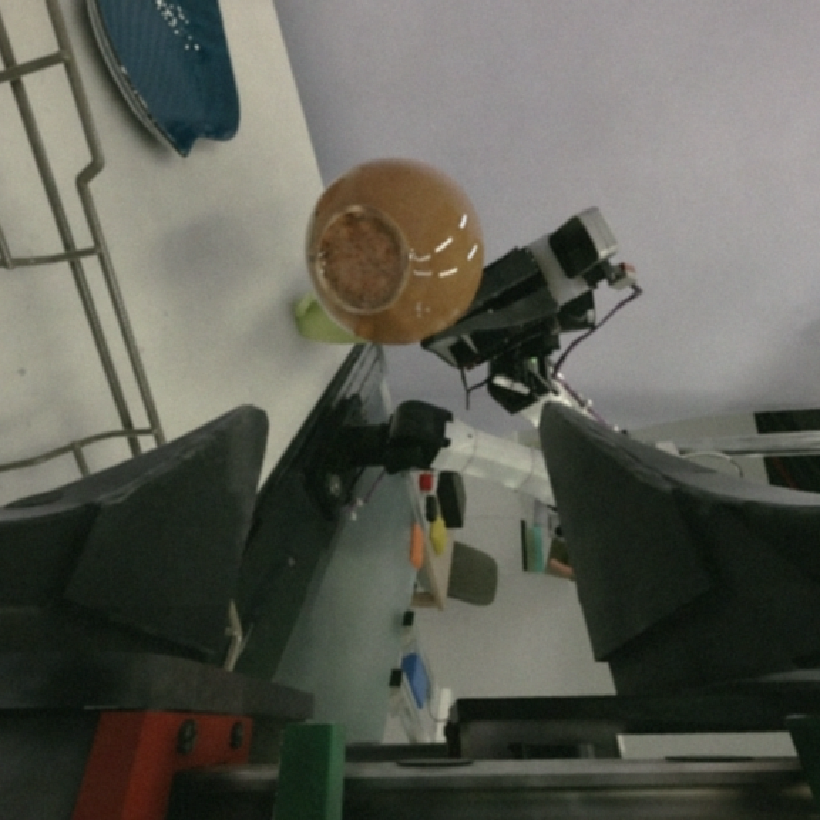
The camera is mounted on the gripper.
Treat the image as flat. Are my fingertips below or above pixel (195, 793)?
above

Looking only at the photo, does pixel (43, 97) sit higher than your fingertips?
yes

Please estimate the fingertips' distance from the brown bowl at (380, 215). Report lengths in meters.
around 0.181 meters

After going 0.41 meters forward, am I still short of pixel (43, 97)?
no

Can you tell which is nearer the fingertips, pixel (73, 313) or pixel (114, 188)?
pixel (73, 313)

